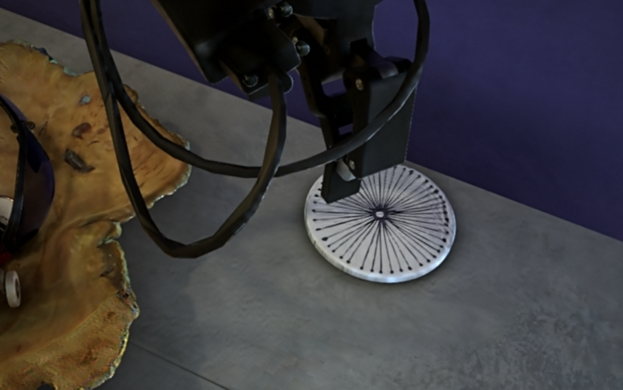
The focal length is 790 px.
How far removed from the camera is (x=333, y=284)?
1.690ft

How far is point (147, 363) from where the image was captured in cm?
46.7

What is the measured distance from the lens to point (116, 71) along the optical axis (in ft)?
0.98

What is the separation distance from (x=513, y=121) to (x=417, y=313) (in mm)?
163

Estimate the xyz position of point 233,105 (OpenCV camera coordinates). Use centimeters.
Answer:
(-6.0, -6.9, 61.3)

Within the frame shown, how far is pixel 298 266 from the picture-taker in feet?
1.71

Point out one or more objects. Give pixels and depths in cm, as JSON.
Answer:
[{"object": "black sunglasses", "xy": [40, 176], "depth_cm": 49.7}]

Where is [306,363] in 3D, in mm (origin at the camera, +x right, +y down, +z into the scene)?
(-3, 101, 477)

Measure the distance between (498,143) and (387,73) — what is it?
260 mm

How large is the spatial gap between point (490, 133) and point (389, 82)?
256 millimetres

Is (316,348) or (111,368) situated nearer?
(111,368)

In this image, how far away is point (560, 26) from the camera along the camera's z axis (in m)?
0.50

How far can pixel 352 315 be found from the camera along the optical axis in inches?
19.74

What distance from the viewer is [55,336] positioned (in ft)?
1.43

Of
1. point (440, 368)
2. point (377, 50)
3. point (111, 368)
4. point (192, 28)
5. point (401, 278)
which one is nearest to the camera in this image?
point (192, 28)

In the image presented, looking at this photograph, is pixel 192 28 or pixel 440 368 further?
pixel 440 368

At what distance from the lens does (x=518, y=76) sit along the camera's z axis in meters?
0.54

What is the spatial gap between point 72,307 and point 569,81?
34.6cm
